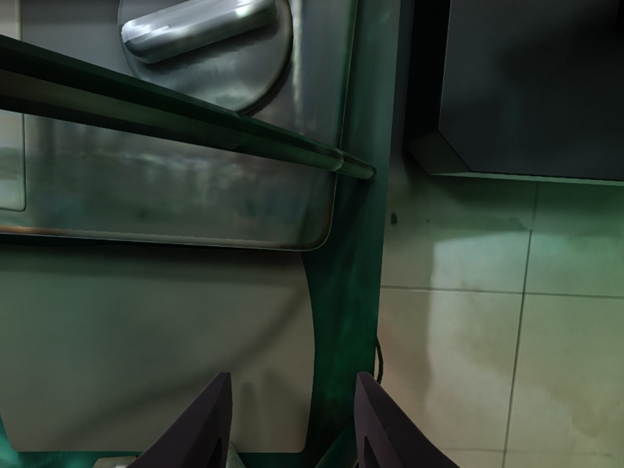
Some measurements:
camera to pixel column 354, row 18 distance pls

The depth is 8.8 centimetres.

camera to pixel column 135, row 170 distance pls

The depth is 8.9 centimetres.

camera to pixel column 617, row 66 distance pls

The depth is 59.5 centimetres.

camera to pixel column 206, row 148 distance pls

The depth is 8.9 centimetres.

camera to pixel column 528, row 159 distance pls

The depth is 61.2 centimetres.

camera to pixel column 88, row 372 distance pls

The depth is 12.6 centimetres.

